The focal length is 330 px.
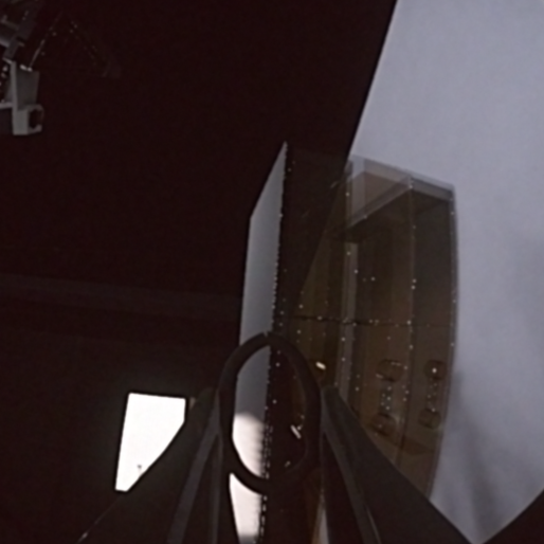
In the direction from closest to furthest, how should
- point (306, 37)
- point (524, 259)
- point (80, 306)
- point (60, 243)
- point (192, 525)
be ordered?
point (192, 525), point (524, 259), point (306, 37), point (60, 243), point (80, 306)

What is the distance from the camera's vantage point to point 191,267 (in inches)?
56.69

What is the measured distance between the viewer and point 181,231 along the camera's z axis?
130.4 centimetres

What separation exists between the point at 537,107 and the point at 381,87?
0.19 m

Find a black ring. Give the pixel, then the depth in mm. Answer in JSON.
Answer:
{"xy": [225, 386], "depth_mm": 96}

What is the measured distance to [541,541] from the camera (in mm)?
7

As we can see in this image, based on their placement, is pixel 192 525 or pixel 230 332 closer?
pixel 192 525

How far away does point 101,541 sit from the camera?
3.7 cm

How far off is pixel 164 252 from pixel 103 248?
0.28m

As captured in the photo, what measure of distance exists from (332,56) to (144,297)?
1.18m

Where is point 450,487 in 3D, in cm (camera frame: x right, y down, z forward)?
(9.7, 11.5, 13.1)

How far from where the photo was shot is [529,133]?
0.368 feet

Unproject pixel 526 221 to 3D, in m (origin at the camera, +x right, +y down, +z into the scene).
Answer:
(0.116, -0.025, 0.117)

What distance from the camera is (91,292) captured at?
50.09 inches

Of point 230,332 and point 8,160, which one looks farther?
point 230,332

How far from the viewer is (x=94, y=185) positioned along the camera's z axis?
43.30 inches

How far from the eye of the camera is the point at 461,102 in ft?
0.53

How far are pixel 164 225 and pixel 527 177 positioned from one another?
4.237 feet
